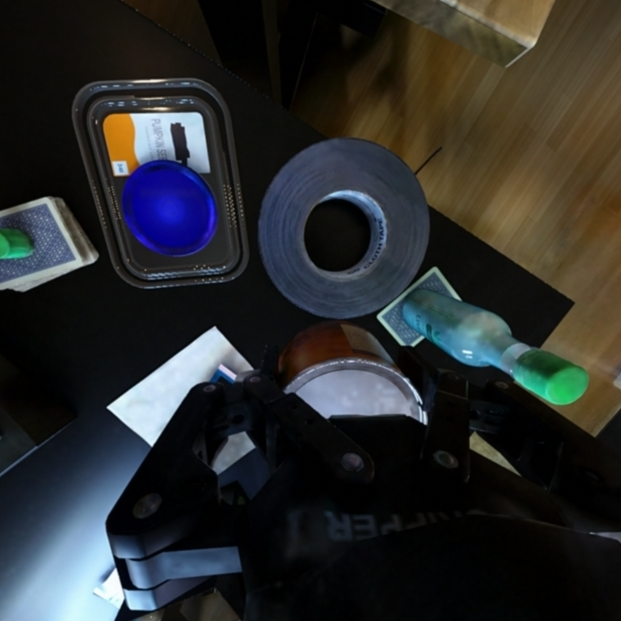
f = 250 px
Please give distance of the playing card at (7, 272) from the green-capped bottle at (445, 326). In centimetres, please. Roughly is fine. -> 41 centimetres
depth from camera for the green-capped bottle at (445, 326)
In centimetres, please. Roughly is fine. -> 21 centimetres
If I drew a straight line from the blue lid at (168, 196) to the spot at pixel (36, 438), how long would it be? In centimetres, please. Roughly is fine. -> 28 centimetres
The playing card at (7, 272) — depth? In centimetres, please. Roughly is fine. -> 24 centimetres
